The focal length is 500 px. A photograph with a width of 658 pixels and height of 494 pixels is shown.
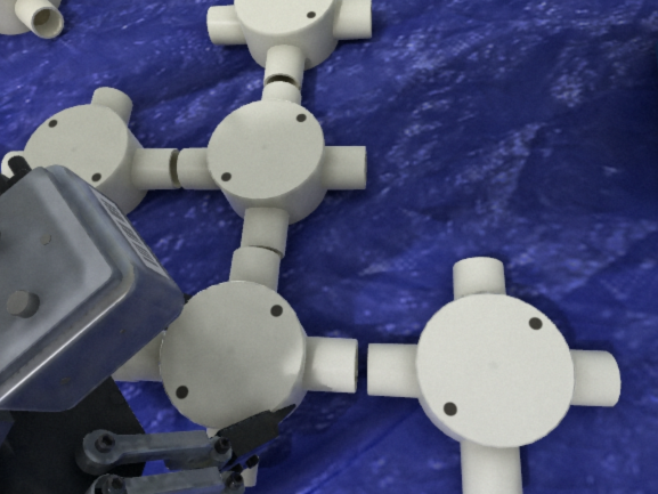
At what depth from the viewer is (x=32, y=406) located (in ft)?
0.34

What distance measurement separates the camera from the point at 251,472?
0.703 feet

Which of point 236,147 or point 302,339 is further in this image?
point 236,147

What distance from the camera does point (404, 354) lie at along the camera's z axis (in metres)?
0.23

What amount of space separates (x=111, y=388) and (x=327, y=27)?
0.841 feet

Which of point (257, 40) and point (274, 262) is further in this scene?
point (257, 40)

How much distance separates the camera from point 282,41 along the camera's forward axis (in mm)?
313

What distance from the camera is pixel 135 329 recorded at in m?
0.11

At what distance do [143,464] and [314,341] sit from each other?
99 millimetres

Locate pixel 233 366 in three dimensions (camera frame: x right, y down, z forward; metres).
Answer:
(-0.042, 0.052, 0.216)

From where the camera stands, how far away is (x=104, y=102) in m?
0.31

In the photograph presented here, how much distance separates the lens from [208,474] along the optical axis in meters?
0.15

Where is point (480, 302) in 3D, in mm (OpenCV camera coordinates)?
(69, 25, 227)

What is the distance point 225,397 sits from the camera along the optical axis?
211mm

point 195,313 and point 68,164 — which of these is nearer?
point 195,313

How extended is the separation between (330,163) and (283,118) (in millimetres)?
37

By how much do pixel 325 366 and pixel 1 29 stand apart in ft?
1.22
